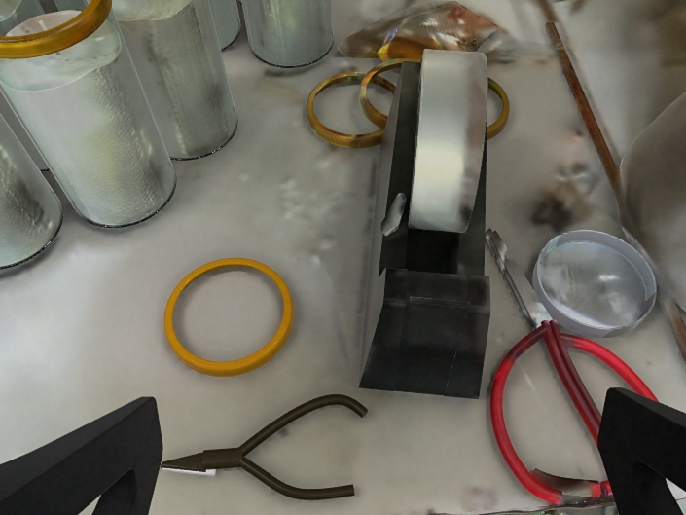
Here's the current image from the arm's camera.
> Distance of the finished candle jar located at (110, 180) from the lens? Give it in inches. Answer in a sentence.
The finished candle jar located at (110, 180) has a depth from the camera of 14.2 in.
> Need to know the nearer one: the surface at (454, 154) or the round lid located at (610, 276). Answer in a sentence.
Comparing how far the surface at (454, 154) and the round lid located at (610, 276) are from the camera, the nearer is the surface at (454, 154).
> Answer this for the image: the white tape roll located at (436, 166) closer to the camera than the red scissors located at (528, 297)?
yes
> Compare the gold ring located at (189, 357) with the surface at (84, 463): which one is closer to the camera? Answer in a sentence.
Between the gold ring located at (189, 357) and the surface at (84, 463), the one more in the foreground is the surface at (84, 463).
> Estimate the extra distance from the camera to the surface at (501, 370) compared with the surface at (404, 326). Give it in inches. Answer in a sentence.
The distance from the camera to the surface at (501, 370) exceeds that to the surface at (404, 326) by 2.0 in.
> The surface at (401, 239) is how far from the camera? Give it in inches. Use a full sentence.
The distance from the camera to the surface at (401, 239) comes out to 12.5 in.
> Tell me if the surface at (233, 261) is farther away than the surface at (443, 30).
no
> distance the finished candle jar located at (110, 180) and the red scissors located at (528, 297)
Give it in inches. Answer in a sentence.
The Euclidean distance from the finished candle jar located at (110, 180) to the red scissors located at (528, 297) measures 10.2 in.
